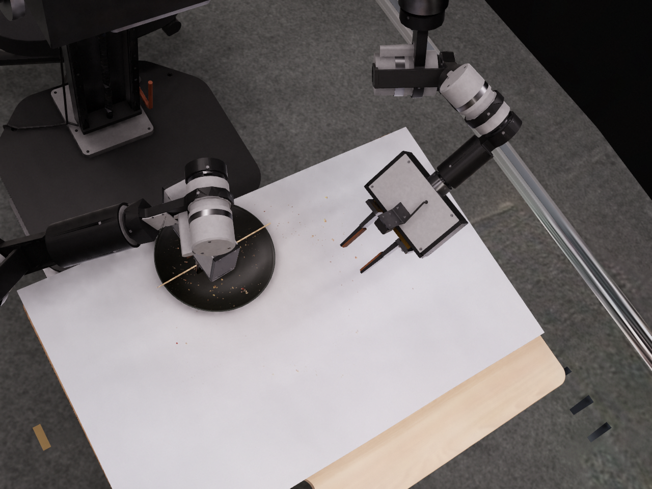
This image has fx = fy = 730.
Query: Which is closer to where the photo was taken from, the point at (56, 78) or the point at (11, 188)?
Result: the point at (11, 188)
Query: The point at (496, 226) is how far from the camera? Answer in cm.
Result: 219cm
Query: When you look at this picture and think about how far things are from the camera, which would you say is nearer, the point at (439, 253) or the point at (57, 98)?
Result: the point at (439, 253)
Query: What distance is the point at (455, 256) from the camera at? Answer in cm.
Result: 140cm
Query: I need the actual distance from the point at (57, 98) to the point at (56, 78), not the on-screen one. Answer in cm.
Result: 47cm
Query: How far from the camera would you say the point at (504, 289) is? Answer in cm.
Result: 139cm
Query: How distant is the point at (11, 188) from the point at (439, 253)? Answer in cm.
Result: 92cm
